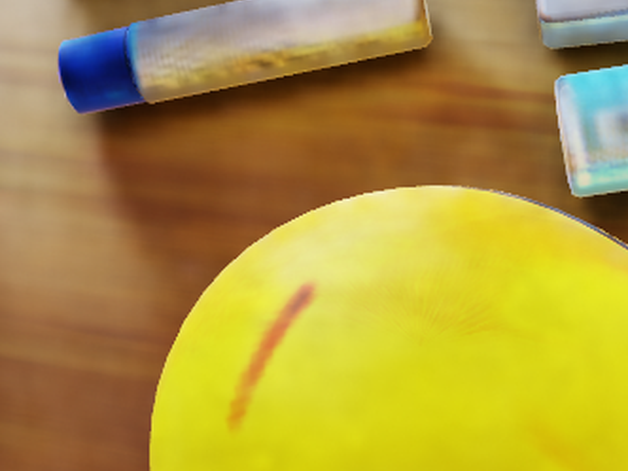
The vector from the white tube at 273,33 to the spot at pixel 91,447 has a length of 14.6 centimetres.
The camera sees the white tube at 273,33 at a depth of 40.4 centimetres.
The straight-line distance between the spot at pixel 80,110 and the spot at pixel 530,384 is 25.2 centimetres.
The range from the camera to the spot at pixel 42,383 is 39.6 centimetres.
Relative to the camera, the spot at pixel 381,256 sits at a depth of 23.2 centimetres.
